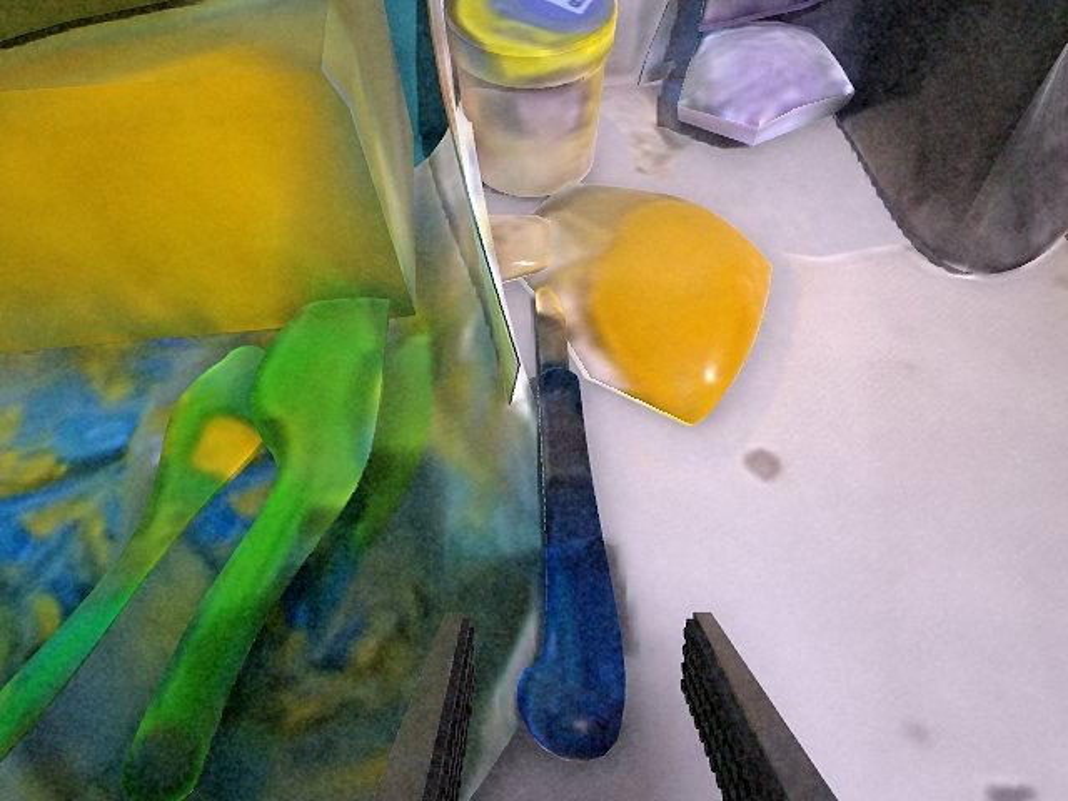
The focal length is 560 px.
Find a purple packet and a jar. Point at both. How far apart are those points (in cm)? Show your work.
Purple packet: at (736, 89), depth ≈ 27.8 cm
Jar: at (523, 137), depth ≈ 26.6 cm
Offset in the image plane ≈ 11.1 cm
Depth offset = 27.8 − 26.6 = 1.2 cm
Distance = √(offset in the image plane² + depth offset²) = √(11.1² + 1.2²) = 11.2 cm
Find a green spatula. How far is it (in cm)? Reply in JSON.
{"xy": [306, 434], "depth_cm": 20.8}
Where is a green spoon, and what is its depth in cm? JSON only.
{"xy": [221, 438], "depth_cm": 22.2}
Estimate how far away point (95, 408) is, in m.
0.235
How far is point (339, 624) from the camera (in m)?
0.197
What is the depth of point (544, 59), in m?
0.230
